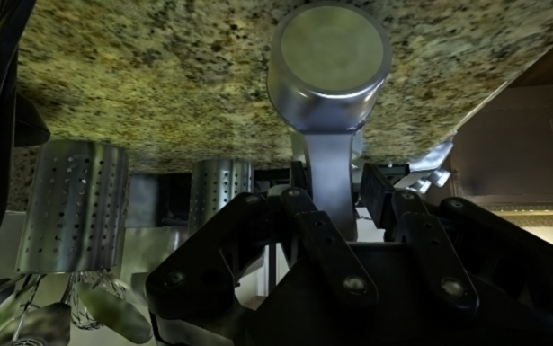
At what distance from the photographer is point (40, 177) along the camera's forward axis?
40.2 centimetres

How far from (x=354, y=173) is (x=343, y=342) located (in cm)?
49.3

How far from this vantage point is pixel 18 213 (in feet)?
1.515

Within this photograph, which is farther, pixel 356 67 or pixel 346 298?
pixel 356 67

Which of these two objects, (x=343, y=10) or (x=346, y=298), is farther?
(x=343, y=10)

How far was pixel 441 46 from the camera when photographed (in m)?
0.202

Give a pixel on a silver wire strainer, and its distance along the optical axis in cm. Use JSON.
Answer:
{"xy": [19, 325], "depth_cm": 36.1}

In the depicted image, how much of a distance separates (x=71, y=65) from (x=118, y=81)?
0.113 feet

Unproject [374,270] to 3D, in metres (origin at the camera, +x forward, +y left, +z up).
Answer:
(0.087, -0.030, -0.029)

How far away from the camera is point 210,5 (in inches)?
6.58

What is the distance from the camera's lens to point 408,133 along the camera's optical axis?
15.22 inches

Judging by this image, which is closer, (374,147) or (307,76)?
(307,76)

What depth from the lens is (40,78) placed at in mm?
251

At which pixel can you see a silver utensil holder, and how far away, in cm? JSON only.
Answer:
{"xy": [84, 253], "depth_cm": 39.6}

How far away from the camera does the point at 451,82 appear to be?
0.252 meters

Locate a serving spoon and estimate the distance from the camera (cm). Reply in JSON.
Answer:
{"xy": [106, 310], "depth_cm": 37.2}

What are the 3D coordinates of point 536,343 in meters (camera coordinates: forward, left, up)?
(0.040, -0.036, -0.024)

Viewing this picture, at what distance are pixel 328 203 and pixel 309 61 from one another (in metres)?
0.077

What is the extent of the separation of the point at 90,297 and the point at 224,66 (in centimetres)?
34.9

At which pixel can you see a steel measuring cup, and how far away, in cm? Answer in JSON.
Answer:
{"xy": [314, 82], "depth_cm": 14.5}

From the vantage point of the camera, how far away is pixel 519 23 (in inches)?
7.03
